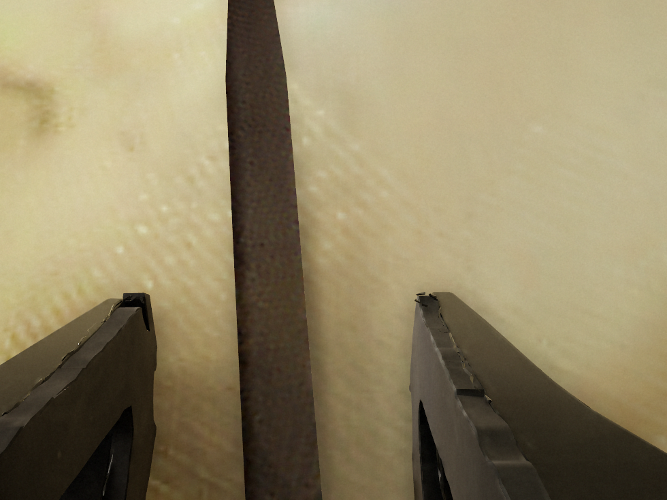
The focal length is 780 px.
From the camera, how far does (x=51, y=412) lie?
0.207 feet

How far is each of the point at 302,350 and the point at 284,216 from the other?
19mm

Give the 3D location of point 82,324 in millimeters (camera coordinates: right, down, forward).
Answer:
(-27, 8, 85)

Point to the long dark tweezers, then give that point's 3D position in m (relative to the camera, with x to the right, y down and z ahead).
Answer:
(262, 200), at (-0.010, -0.007, 0.108)

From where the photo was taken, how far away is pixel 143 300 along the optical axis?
9.3 centimetres

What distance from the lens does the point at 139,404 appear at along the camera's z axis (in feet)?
0.298

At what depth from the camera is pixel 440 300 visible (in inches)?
3.60

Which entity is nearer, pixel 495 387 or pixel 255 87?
pixel 495 387

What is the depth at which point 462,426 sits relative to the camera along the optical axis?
6.0 centimetres

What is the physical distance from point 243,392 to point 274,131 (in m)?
0.038

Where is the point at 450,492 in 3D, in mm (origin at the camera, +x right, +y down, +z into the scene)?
(13, 26, 84)

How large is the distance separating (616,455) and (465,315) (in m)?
0.034

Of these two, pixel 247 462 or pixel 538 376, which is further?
pixel 247 462

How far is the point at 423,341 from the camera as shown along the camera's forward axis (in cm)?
8.4

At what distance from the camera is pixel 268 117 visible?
11.3cm

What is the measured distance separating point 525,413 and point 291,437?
0.138 feet

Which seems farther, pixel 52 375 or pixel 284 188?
pixel 284 188

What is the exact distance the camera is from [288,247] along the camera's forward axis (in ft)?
0.343
